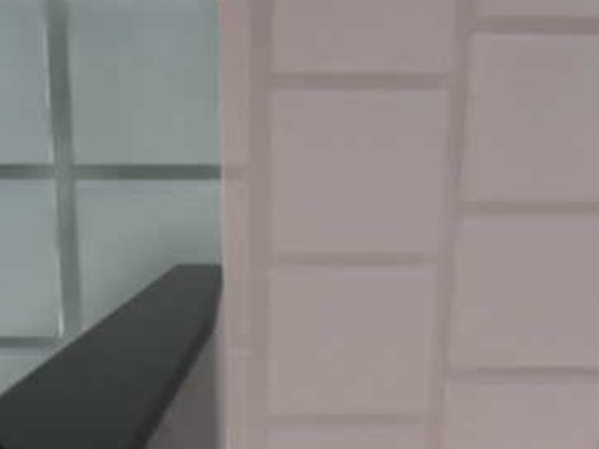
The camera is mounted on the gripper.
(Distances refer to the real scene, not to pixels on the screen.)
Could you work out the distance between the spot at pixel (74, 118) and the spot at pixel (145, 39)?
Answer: 0.4in
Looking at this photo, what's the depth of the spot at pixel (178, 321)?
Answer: 3.7in
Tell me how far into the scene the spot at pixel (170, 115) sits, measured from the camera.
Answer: 4.8in
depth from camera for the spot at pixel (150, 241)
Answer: 5.0in
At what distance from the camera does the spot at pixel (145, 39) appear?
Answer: 4.7in
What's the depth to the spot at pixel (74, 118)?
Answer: 4.8in
